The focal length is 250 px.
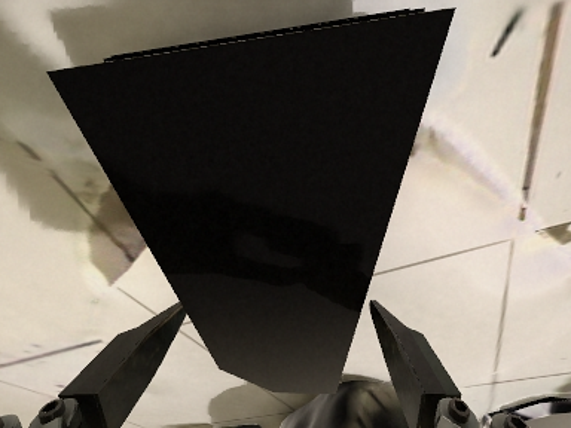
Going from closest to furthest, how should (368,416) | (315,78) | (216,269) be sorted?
(315,78)
(216,269)
(368,416)

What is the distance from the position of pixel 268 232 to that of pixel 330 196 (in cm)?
2.8

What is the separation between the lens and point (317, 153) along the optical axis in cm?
7.5

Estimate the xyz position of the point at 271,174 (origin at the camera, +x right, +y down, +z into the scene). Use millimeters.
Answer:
(-4, -13, 81)

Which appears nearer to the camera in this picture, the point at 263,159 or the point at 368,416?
the point at 263,159

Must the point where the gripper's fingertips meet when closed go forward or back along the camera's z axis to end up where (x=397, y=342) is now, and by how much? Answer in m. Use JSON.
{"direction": "back", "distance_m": 0.055}

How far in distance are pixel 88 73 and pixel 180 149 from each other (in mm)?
26

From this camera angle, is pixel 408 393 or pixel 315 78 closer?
pixel 315 78

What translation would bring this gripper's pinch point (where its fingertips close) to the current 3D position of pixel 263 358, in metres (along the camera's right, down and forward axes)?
(-0.012, 0.049, 0.017)

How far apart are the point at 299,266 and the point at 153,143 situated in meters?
0.070

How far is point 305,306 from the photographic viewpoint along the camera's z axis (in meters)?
0.126

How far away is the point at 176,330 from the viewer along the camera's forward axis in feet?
0.416

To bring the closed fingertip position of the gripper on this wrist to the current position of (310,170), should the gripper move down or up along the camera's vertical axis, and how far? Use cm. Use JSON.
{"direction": "up", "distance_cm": 6.1}

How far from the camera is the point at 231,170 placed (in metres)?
0.081

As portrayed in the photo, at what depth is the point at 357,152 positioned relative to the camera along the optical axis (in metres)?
0.074

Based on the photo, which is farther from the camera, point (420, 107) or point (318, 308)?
point (318, 308)

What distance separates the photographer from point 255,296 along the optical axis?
0.400ft

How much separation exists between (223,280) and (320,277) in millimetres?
44

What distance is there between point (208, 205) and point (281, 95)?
1.78 inches

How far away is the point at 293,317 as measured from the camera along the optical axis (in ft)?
0.434

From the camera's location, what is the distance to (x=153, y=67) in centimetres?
6.4

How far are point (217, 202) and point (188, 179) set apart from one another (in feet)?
0.040

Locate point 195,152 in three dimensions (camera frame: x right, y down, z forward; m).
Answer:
(-0.027, -0.019, 0.078)

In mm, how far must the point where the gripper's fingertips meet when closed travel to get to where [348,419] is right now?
236

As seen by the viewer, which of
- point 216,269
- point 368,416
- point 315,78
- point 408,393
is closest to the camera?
point 315,78

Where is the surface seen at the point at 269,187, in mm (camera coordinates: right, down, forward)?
(-5, -9, 84)

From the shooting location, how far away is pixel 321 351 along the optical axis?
0.156m
